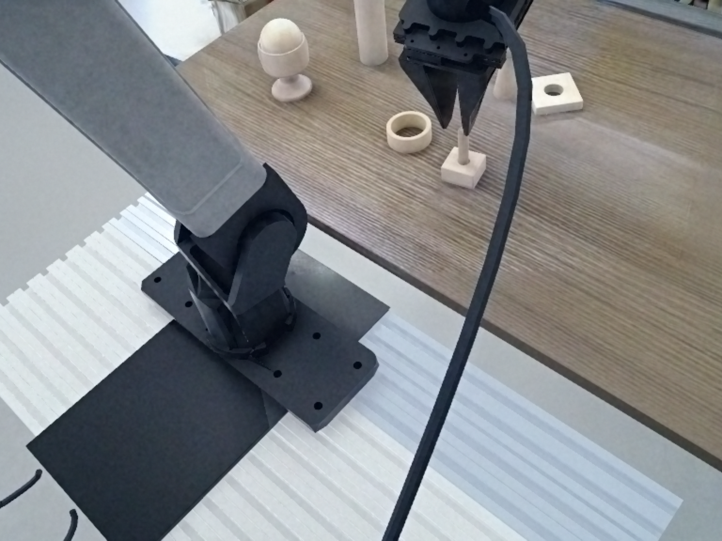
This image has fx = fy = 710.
Q: How far is the light wooden egg cup at [299, 85] from me, looking through this camera?
A: Around 70 cm.
Q: Depth of the spot at pixel [632, 223] from the viewer?
A: Its depth is about 56 cm.
Q: does the light cylinder at [373, 27] sit further than 28 cm away from the lens
(yes/no)
A: Yes
Q: Estimate the distance from the camera to the light wooden ring at [408, 116].
A: Somewhere near 65 cm.
Q: Between the spot at pixel [597, 89] and the spot at pixel [173, 308], which is further from where the shot was taken?
A: The spot at pixel [597, 89].
Q: Depth to the light square block at [448, 173], please.
A: 60 cm or so.
